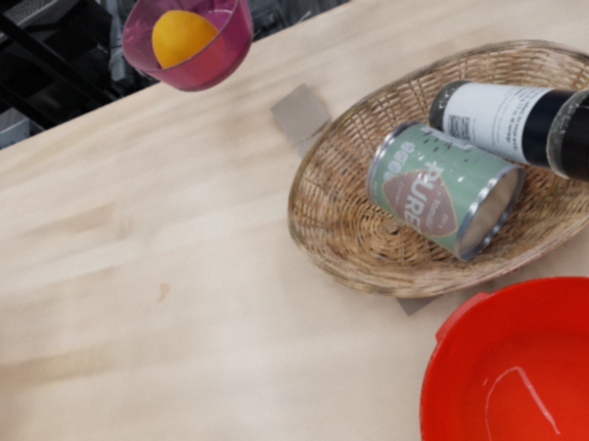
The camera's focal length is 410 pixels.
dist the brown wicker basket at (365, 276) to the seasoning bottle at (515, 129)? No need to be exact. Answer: approx. 13 cm
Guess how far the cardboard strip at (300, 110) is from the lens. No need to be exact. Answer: approx. 39 cm
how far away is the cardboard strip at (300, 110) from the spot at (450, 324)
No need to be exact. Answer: approx. 25 cm
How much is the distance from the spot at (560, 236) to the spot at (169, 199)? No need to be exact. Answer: approx. 35 cm
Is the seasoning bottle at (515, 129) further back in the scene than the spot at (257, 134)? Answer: no
